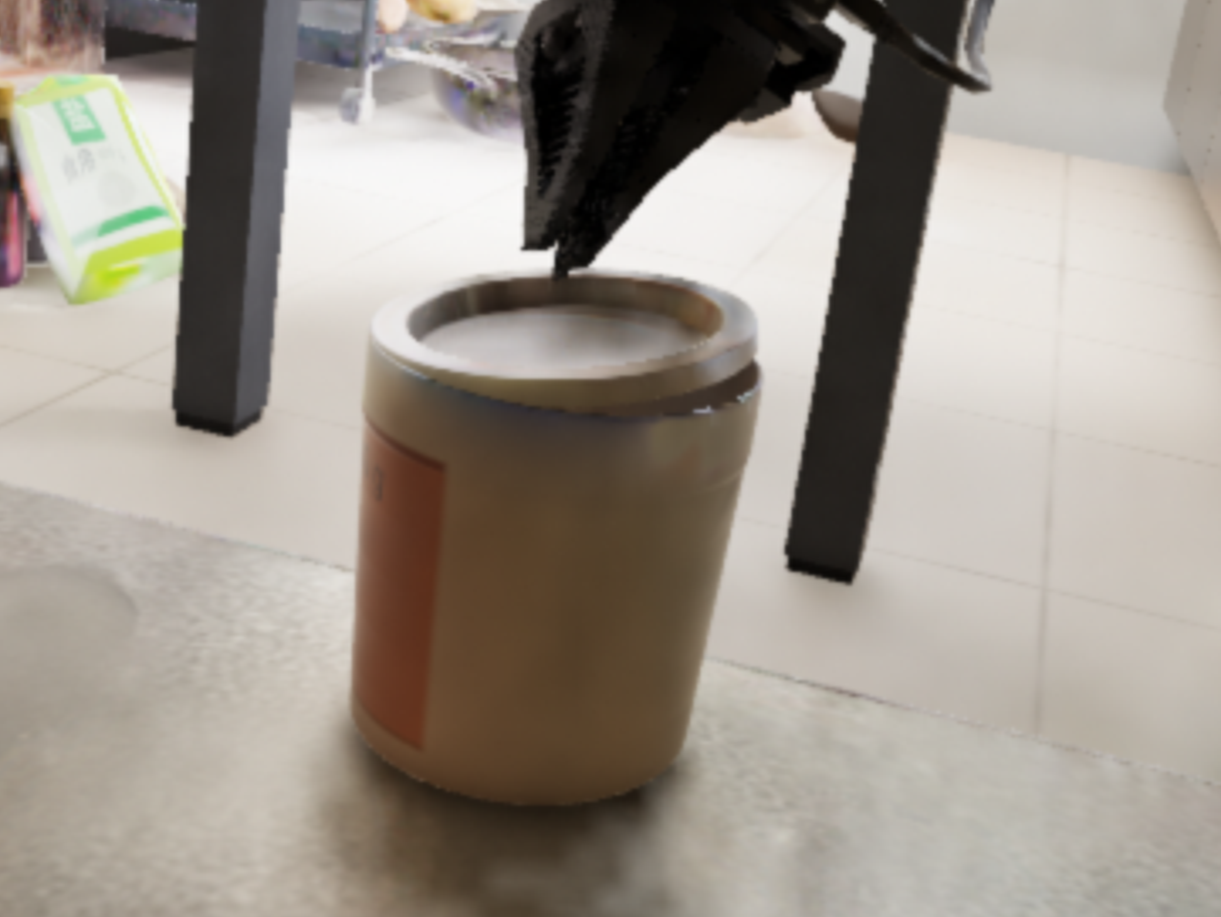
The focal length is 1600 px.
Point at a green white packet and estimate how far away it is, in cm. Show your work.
Position in the image: (89, 123)
Opposite edges: (50, 78), (135, 290)
Size in pixels = sqrt((135 - 50)^2 + (290 - 78)^2) = 228 px
Actual size ≈ 17.0 cm
Distance from the camera = focal length * actual size / size in pixels = 1600 * 17.0 / 228 = 119.3 cm
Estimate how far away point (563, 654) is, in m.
0.418
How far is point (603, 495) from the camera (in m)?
0.404
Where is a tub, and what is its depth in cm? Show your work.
Position in the image: (542, 675)
Opposite edges: (355, 564), (720, 587)
Size in pixels = sqrt((720 - 355)^2 + (587 - 564)^2) = 366 px
Actual size ≈ 10.0 cm
Distance from the camera = focal length * actual size / size in pixels = 1600 * 10.0 / 366 = 43.7 cm
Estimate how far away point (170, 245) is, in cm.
124.6
